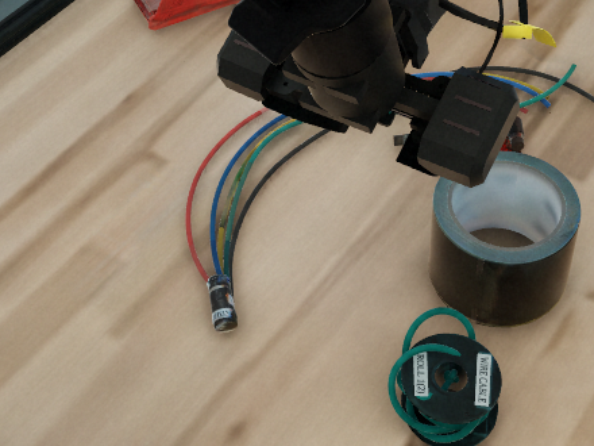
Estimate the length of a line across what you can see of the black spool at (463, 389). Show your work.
True size: about 6.2 cm
Endpoints: (403, 389), (500, 389)
Size in the image = 500 - 403 = 97 px
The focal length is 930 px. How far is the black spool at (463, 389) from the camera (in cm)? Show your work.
Depth = focal length * true size / size in the image = 930 * 6.2 / 97 = 59.4 cm
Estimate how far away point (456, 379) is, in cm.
61.7
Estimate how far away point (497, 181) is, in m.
0.69
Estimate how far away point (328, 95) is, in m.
0.51
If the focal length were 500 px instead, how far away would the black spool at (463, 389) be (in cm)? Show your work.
Depth = focal length * true size / size in the image = 500 * 6.2 / 97 = 32.0 cm
